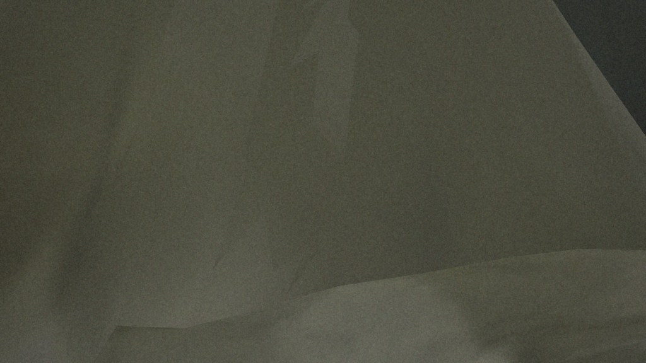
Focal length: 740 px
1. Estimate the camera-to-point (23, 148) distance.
0.097 meters
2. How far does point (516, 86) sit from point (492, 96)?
0.005 meters
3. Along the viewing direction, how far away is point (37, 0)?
0.128 meters
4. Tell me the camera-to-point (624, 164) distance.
0.111 meters
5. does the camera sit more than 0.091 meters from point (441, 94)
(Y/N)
Y
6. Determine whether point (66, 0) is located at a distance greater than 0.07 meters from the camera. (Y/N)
Y
